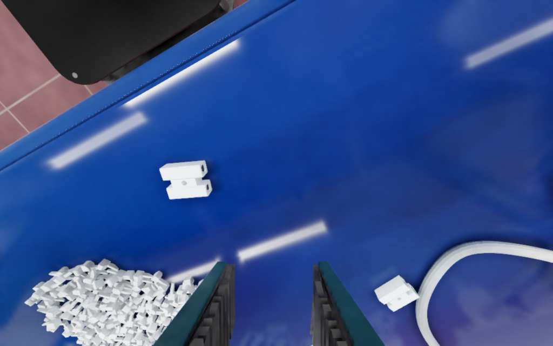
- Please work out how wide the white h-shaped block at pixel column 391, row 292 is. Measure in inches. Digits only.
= 0.9
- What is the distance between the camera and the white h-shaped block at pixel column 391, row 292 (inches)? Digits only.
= 5.1
